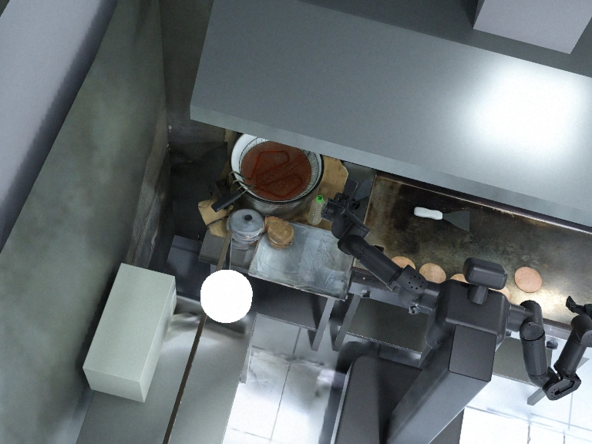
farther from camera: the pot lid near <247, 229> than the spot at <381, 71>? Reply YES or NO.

YES

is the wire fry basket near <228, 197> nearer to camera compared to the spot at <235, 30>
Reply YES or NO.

NO

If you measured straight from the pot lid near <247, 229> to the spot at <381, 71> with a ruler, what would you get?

125 centimetres

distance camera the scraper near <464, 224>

369 centimetres

